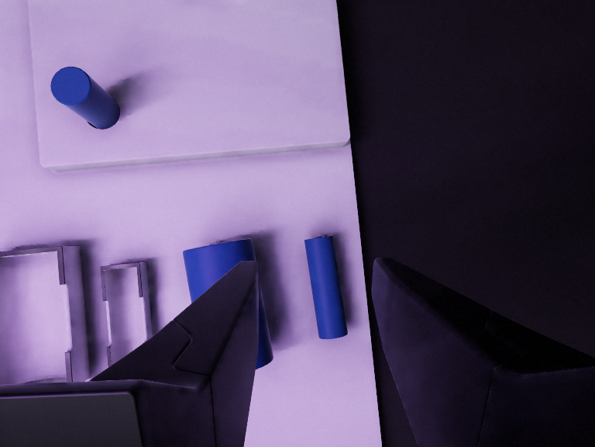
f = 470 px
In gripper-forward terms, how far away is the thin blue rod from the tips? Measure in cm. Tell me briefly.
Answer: Roughly 9.6 centimetres.
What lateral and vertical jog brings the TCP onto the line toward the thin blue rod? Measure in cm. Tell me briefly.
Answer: 1.8 centimetres right and 6.1 centimetres down, then it's aligned.
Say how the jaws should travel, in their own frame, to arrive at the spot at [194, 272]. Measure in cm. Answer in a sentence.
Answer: In the gripper's own frame, the offset from the fingertips to the spot at [194, 272] is 4.5 centimetres left, 4.5 centimetres down and 8.7 centimetres forward.
